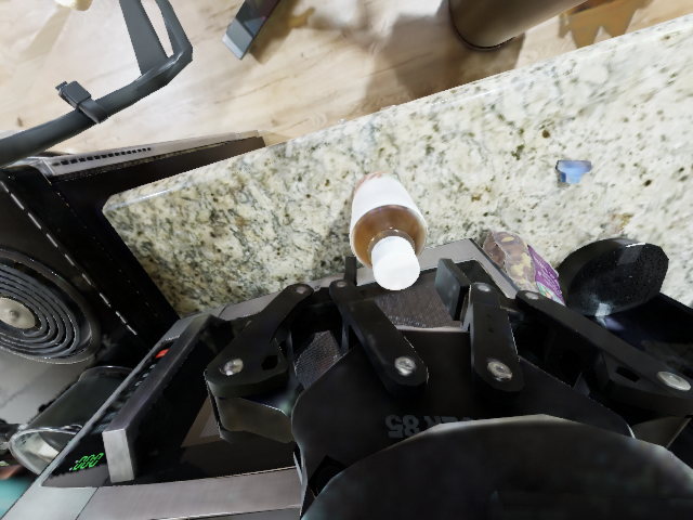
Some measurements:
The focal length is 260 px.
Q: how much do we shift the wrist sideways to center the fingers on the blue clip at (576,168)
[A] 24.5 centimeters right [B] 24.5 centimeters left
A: A
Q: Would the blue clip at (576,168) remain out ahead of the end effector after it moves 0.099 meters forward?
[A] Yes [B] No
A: A
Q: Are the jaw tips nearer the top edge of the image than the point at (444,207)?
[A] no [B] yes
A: A
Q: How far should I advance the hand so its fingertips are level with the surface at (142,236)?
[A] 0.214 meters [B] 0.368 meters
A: A
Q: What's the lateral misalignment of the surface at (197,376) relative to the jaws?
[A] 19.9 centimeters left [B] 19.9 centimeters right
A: A
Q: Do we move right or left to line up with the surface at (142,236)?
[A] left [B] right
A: A
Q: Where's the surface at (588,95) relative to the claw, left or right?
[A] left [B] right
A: B
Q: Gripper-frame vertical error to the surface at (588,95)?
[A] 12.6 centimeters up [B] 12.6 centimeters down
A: A
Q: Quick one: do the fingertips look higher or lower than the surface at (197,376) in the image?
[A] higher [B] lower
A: A
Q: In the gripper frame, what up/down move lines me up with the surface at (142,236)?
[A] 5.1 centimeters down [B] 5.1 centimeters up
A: A
